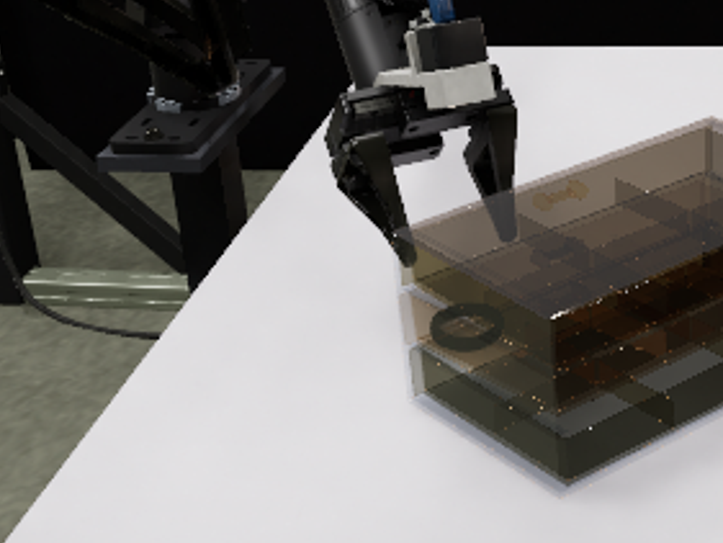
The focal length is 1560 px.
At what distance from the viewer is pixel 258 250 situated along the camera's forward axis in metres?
1.073

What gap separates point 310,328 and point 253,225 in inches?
6.71

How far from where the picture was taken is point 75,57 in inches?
96.23

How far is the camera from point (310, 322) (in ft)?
3.181

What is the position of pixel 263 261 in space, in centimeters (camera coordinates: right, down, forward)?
(-6.5, -0.7, 105.8)

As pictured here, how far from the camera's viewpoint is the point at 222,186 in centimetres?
130.7

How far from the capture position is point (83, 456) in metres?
0.858

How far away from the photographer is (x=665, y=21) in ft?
7.050

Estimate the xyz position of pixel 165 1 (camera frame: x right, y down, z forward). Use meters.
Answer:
(-0.076, -0.106, 0.621)

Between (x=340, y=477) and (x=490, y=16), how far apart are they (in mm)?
1513

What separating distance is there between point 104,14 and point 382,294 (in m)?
0.444

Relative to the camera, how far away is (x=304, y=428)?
0.858m

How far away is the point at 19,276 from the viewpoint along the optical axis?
2.377m
